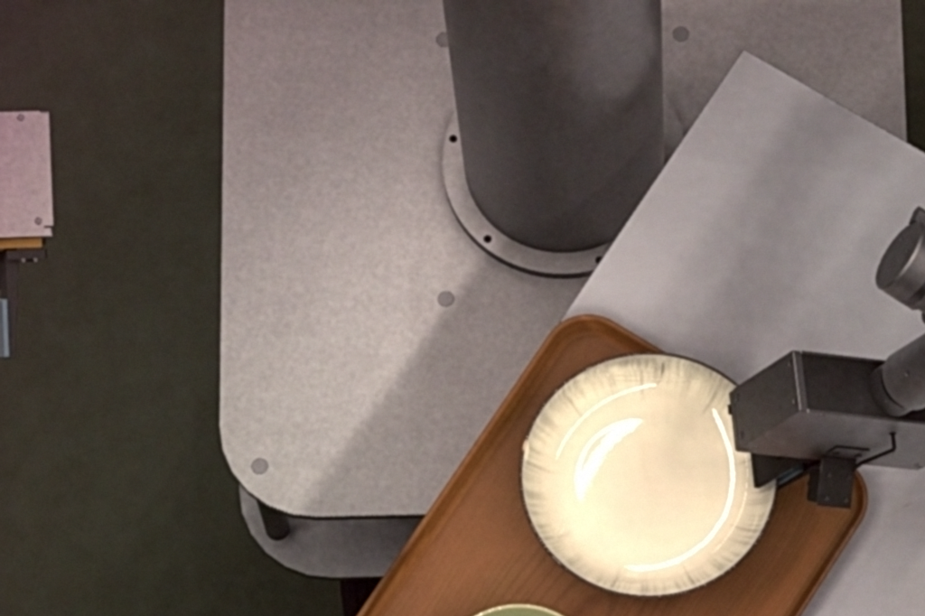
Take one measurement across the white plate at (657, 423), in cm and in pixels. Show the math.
True size ≈ 17.9 cm
Edge pixels: (593, 363), (693, 591)
Apparent size = sqrt((693 - 593)^2 + (591 - 363)^2) = 249 px
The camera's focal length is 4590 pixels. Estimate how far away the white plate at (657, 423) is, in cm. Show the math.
Depth = focal length * true size / apparent size = 4590 * 17.9 / 249 = 330.0 cm
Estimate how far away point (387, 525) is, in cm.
367.1
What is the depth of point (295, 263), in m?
3.576
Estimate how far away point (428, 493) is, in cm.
351.0
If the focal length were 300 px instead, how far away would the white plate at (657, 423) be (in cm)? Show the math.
Depth = focal length * true size / apparent size = 300 * 17.9 / 249 = 21.6 cm
